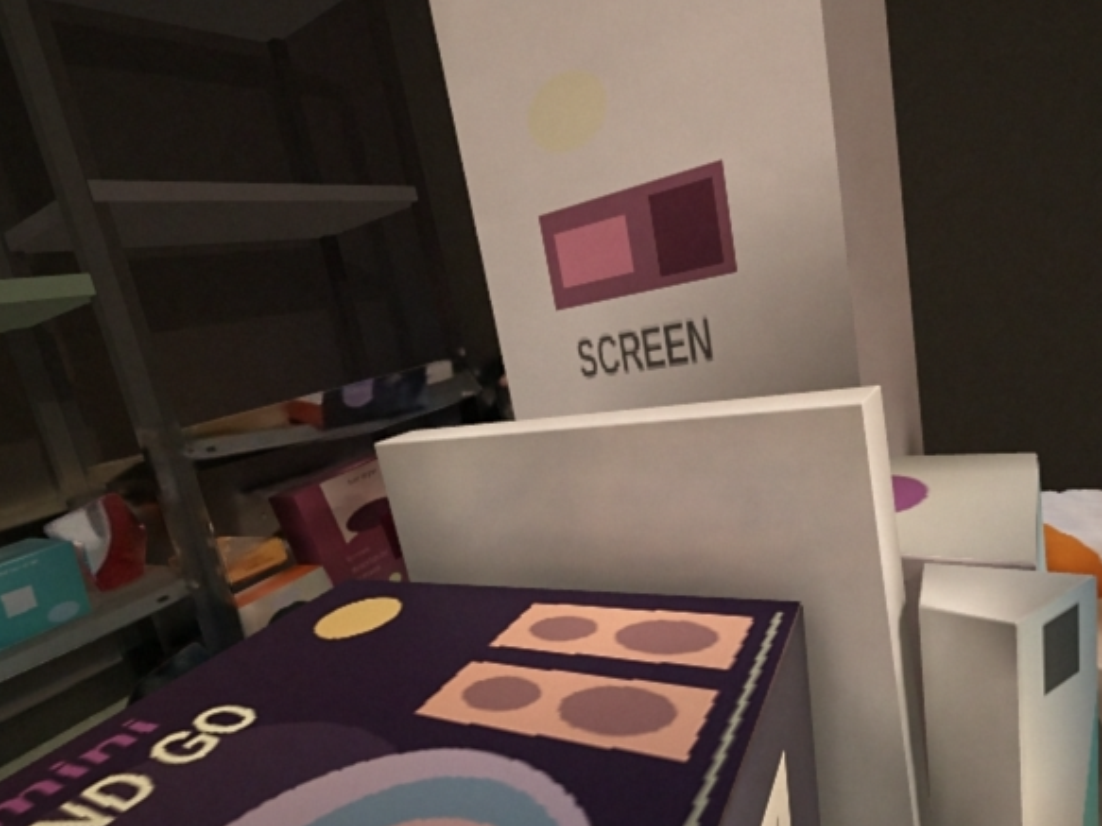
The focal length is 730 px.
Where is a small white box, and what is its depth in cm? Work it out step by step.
Position in the image: (1010, 726)
Edges: (928, 774), (1098, 774)
Size in pixels = 1098 - 928 = 170 px
Physical size: about 3.4 cm
Distance = focal length * physical size / size in pixels = 730 * 3.4 / 170 = 14.6 cm
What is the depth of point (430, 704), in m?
0.15
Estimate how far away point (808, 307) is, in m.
0.33
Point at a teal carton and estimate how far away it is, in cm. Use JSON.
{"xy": [38, 602], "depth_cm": 107.4}
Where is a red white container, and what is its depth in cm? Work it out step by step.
Position in the image: (104, 528)
Edges: (83, 506), (121, 583)
Size in pixels = sqrt((121 - 83)^2 + (583 - 506)^2) = 86 px
Physical size: about 14.7 cm
Distance = focal length * physical size / size in pixels = 730 * 14.7 / 86 = 124.8 cm
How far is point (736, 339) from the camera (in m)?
0.35
